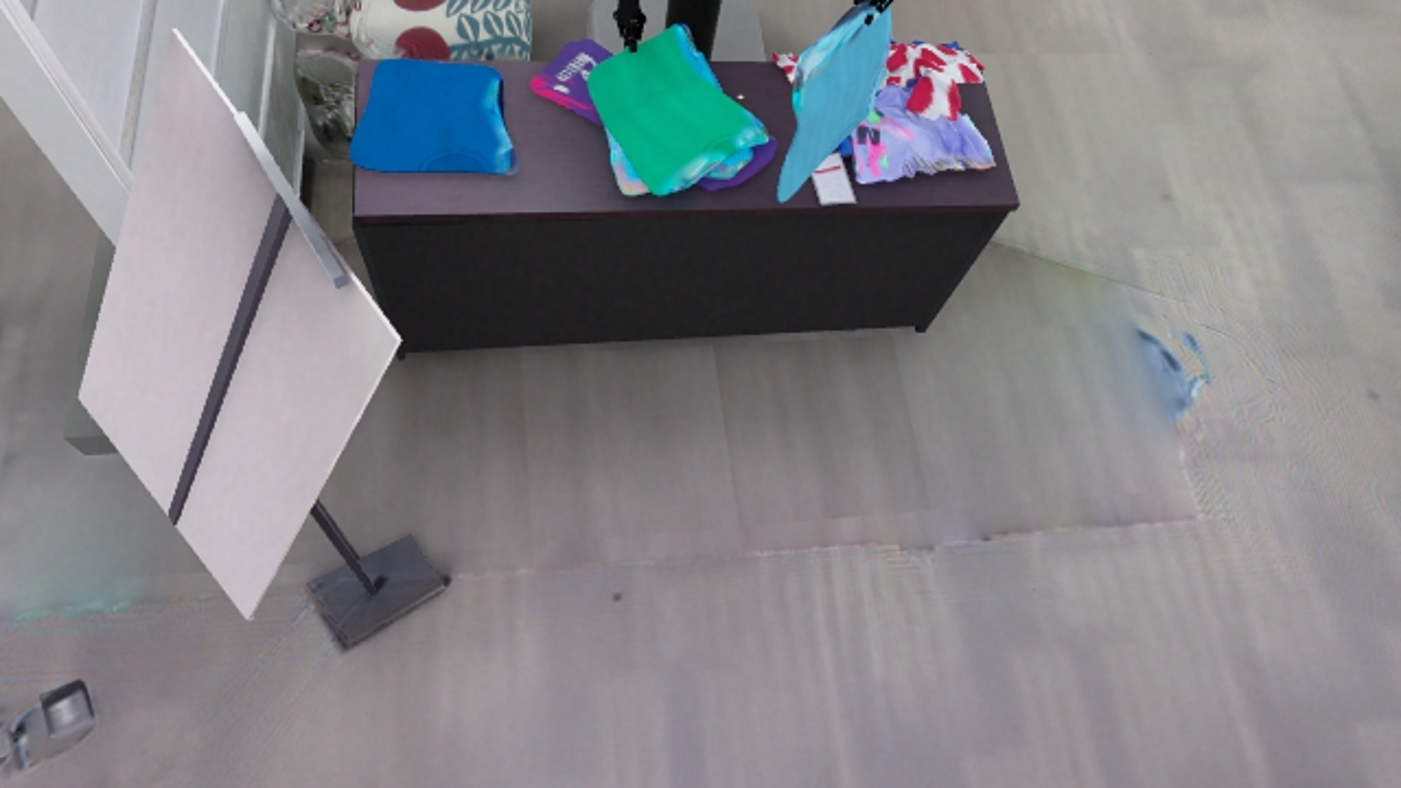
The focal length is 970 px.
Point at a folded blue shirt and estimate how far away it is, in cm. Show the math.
Pixel: (403, 101)
Edges: (363, 115), (503, 118)
Apparent size = √((503 − 363)² + (118 − 115)²) = 140 px
Real size ≈ 28.2 cm
Distance = focal length × real size ÷ apparent size = 970 × 28.2 ÷ 140 = 195.4 cm
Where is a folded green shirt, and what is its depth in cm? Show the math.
Pixel: (681, 130)
Edges: (635, 52), (712, 168)
Apparent size = √((712 − 635)² + (168 − 52)²) = 139 px
Real size ≈ 30.3 cm
Distance = focal length × real size ÷ apparent size = 970 × 30.3 ÷ 139 = 211.4 cm
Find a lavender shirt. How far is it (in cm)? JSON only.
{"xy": [896, 154], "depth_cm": 207.9}
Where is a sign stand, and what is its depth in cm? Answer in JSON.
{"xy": [233, 379], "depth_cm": 128.5}
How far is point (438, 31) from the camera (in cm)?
237.5
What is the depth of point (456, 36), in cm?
238.7
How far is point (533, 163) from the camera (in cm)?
200.3
